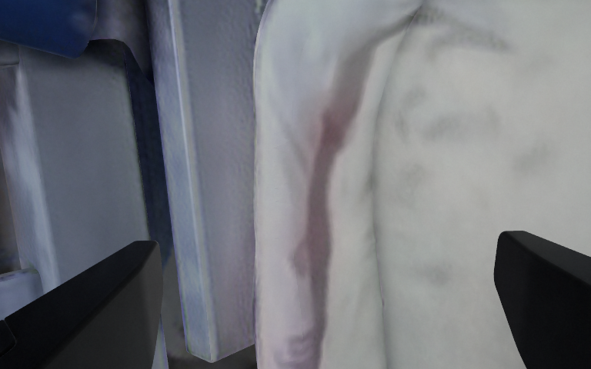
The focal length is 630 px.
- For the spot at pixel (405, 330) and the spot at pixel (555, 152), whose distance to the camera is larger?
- the spot at pixel (405, 330)
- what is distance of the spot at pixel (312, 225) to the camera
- 24cm
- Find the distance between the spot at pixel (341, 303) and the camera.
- 26cm
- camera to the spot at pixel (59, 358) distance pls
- 7cm
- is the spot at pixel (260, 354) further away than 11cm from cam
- yes
